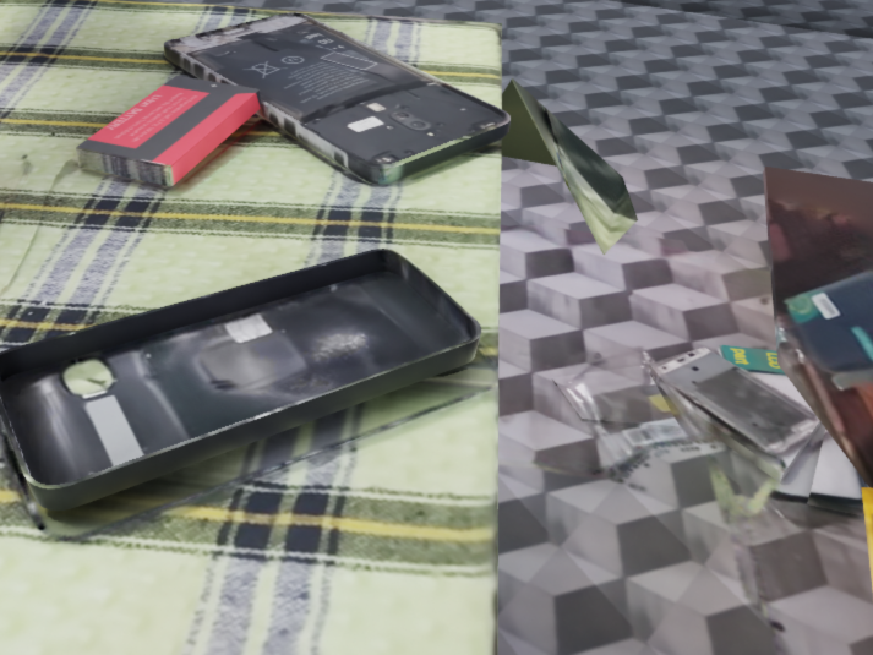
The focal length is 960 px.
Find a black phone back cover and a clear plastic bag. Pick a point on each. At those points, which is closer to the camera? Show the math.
Black phone back cover: at (167, 375), depth ≈ 26.1 cm
Clear plastic bag: at (614, 399), depth ≈ 97.7 cm
Comparison: 26.1 < 97.7
Closer to the camera: black phone back cover
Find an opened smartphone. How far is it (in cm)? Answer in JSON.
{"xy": [325, 69], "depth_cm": 42.5}
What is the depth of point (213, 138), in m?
0.372
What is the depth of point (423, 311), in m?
0.283
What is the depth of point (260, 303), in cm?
28.3
